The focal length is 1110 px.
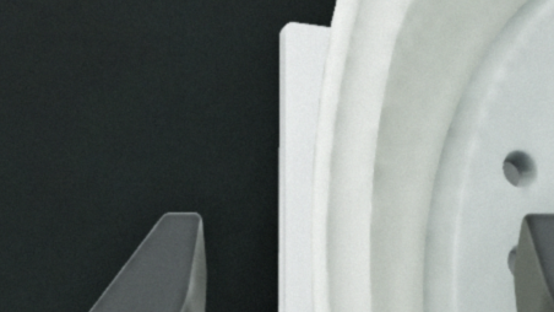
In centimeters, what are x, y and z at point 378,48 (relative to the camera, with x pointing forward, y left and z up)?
(14.0, -1.3, 1.4)

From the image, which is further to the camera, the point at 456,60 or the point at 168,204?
the point at 456,60

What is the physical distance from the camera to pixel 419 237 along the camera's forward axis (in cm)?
18.0

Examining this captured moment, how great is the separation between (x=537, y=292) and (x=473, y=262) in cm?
6.2

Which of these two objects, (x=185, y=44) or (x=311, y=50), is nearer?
(x=311, y=50)

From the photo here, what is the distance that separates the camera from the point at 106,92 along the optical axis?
6.76 inches

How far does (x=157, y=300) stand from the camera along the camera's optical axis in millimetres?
108

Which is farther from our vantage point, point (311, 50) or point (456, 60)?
point (456, 60)

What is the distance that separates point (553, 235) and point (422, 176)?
0.219 feet

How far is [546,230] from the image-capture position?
0.385 feet

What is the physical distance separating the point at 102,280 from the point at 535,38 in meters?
0.084

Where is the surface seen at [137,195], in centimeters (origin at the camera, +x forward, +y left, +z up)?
(16.9, 2.1, -0.6)

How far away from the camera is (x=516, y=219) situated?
0.180 m

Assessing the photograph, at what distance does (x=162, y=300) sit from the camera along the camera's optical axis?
0.353 ft

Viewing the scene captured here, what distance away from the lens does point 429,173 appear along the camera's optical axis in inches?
7.23

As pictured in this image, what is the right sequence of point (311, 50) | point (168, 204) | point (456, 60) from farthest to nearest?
point (456, 60), point (168, 204), point (311, 50)

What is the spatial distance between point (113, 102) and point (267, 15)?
31 mm

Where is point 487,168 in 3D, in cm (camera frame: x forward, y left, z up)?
(18.1, -3.4, -0.2)

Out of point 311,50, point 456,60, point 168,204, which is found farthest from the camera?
point 456,60

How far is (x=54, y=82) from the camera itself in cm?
17.0

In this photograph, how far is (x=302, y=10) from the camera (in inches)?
7.33

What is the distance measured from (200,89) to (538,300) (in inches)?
3.11
